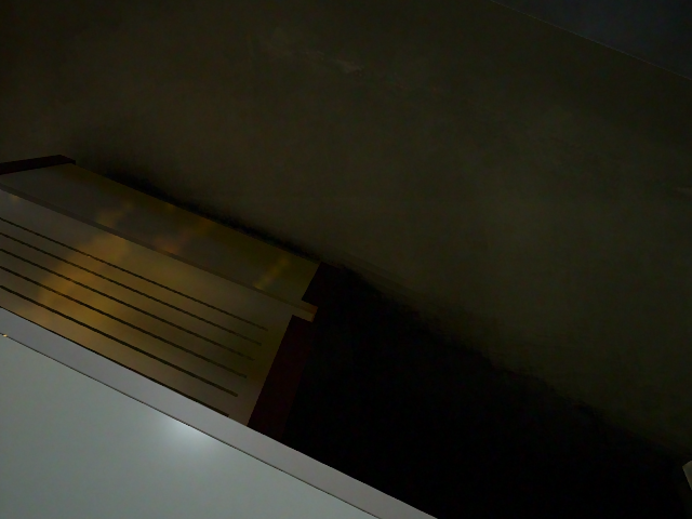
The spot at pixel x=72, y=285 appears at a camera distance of 10.4 inches.
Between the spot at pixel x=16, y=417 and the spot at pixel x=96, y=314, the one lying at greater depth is the spot at pixel x=96, y=314.
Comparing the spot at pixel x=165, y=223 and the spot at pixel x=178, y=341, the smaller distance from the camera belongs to the spot at pixel x=178, y=341.
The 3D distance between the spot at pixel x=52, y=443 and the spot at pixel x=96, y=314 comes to 5.4 inches.
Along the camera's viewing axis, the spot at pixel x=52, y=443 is 5.2 inches out.
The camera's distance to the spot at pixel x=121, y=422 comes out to 5.7 inches.
